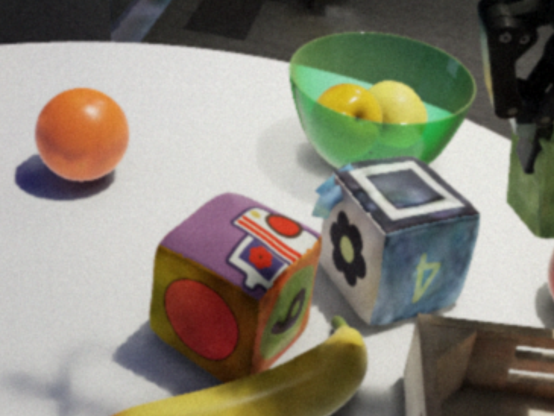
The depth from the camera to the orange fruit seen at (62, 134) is 0.670 m.
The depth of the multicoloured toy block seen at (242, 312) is 0.522 m.
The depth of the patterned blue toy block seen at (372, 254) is 0.583 m.
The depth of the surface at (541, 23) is 0.411 m.
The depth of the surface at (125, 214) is 0.685 m.
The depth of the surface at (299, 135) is 0.800 m.
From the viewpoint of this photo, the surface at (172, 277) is 0.540 m away.
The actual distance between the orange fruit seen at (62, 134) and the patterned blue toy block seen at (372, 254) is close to 0.250 m.
